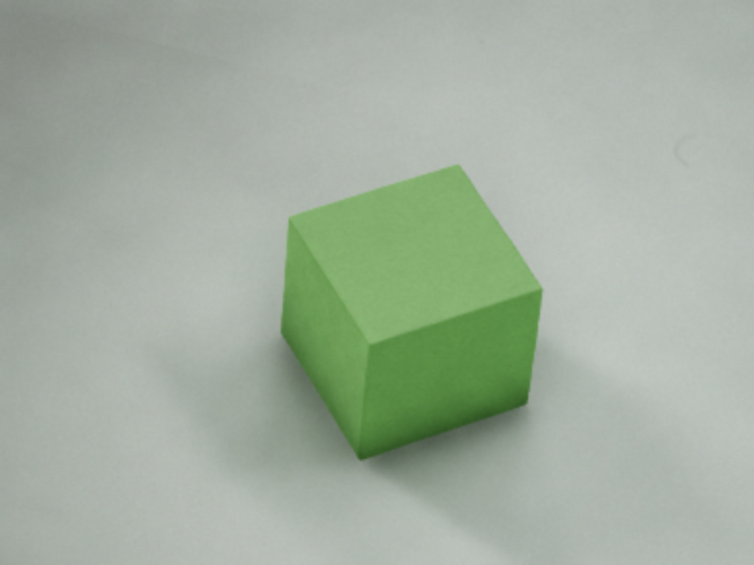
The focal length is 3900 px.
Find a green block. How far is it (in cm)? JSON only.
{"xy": [389, 340], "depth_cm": 68.5}
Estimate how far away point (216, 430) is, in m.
0.709
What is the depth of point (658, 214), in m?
0.755
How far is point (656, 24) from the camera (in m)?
0.791
